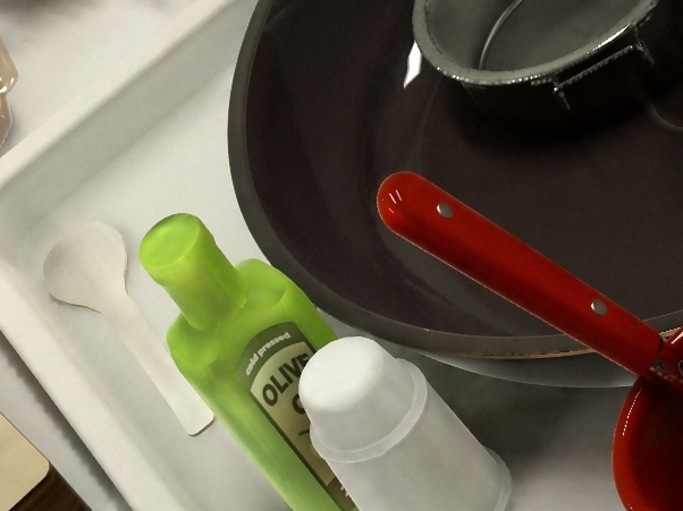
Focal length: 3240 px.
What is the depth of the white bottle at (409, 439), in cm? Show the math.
Real span ≈ 3.9 cm
Endpoints: (349, 495), (447, 405)
Span in the image = √((447 - 349)² + (495 - 405)²) = 133 px
Depth = focal length · real span / span in the image = 3240 · 3.9 / 133 = 95.0 cm
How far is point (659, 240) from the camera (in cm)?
100.5
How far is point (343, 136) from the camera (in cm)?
109.2
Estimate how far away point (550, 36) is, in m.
1.091
